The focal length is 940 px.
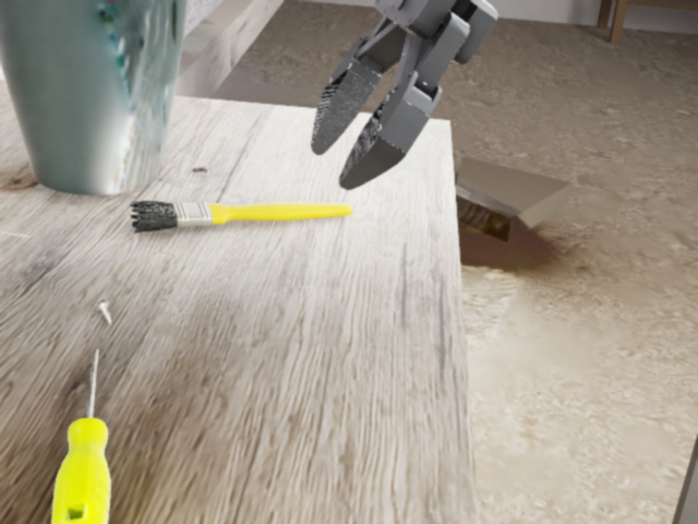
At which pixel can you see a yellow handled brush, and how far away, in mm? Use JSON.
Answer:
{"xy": [165, 219], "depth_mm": 678}

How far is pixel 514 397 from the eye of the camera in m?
1.889

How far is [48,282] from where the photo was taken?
0.604 metres

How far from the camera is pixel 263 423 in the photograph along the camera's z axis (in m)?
0.484

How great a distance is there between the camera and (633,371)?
2.011 meters

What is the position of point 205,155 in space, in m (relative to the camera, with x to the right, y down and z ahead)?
(-0.128, -0.095, 0.834)

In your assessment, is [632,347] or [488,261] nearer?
[632,347]

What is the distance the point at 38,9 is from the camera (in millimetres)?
647

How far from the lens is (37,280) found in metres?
0.606

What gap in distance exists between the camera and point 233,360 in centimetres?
53.5

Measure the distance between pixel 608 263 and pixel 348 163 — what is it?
76.77 inches

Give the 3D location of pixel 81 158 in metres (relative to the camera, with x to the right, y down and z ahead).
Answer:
(-0.204, -0.079, 0.713)

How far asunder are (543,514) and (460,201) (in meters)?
1.241

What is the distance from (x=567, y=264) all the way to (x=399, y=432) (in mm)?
2064

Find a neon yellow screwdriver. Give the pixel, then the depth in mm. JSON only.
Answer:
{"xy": [75, 500], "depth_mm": 389}

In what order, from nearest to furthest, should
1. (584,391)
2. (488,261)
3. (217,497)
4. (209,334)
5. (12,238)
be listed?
1. (217,497)
2. (209,334)
3. (12,238)
4. (584,391)
5. (488,261)

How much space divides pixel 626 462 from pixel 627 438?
7.8 centimetres

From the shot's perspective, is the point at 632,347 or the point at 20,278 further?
the point at 632,347

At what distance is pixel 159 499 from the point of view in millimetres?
427
